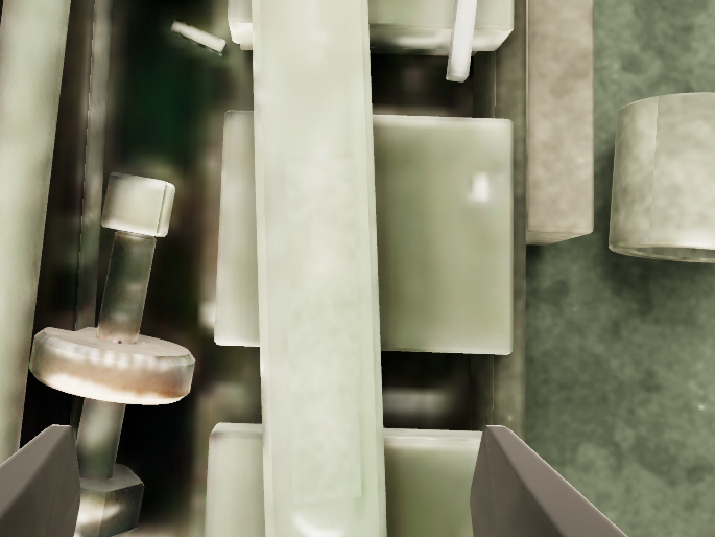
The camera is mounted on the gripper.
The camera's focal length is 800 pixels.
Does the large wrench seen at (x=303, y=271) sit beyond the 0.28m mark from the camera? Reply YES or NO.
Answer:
NO.
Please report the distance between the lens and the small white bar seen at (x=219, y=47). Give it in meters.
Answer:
Approx. 0.182m.
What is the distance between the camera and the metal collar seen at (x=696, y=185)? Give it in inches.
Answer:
Approx. 6.8in.
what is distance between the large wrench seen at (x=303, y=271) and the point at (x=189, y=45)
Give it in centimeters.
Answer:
Approx. 7.5cm.
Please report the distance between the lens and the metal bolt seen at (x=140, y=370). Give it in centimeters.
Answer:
Approx. 15.0cm.
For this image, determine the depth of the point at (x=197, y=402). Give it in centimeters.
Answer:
Approx. 18.1cm.
